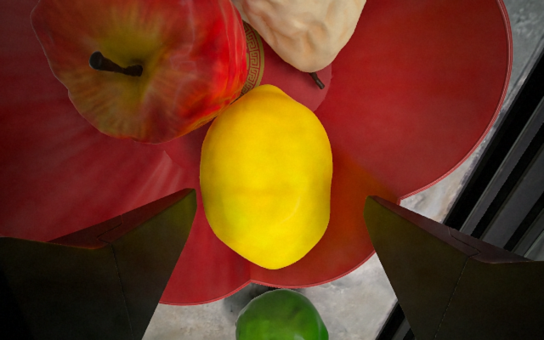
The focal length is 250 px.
**Question:** Is the large yellow lemon near x=286, y=169 at a shallower depth than point x=512, y=122?
A. Yes
B. No
**Answer:** A

**Question:** Is it point x=237, y=82 or point x=55, y=147 that's farther from the camera?
A. point x=237, y=82
B. point x=55, y=147
**Answer:** B

**Question:** What's the depth to point x=324, y=298?
A. 45cm
B. 21cm
**Answer:** B

**Question:** How far is point x=55, y=147 away from the large yellow lemon near x=286, y=169?
A. 4cm
B. 2cm
C. 13cm
D. 7cm
**Answer:** C

**Question:** farther from camera: point x=166, y=232 than point x=407, y=336?
A. Yes
B. No
**Answer:** B

